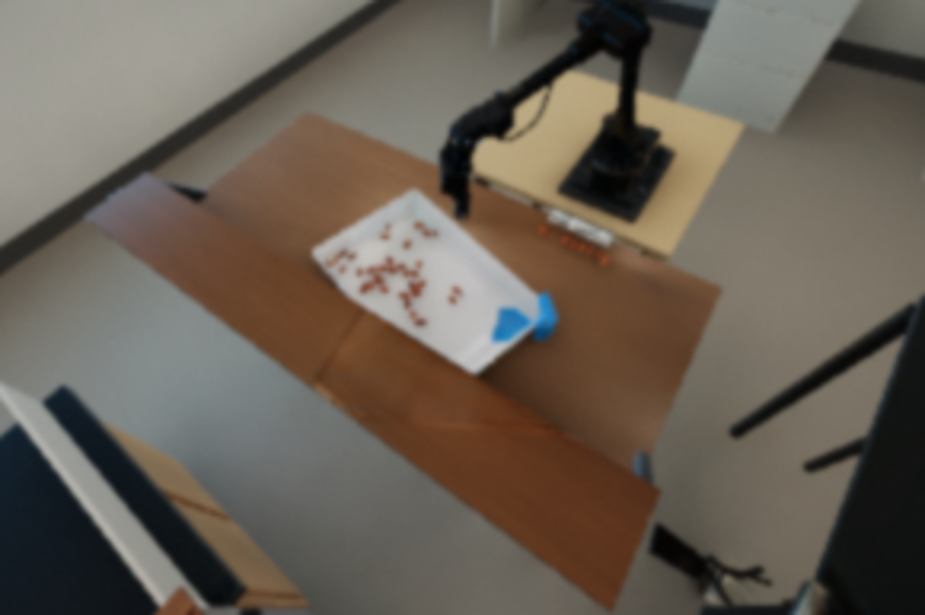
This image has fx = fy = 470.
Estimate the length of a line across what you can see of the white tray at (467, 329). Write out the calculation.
Actual size ~ 37.3 cm
Edge pixels: (357, 223), (512, 347)
Size in the image = sqrt((512 - 357)**2 + (347 - 223)**2) = 198 px
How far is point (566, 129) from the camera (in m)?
1.13
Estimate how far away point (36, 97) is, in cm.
178.2
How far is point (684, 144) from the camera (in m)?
1.07
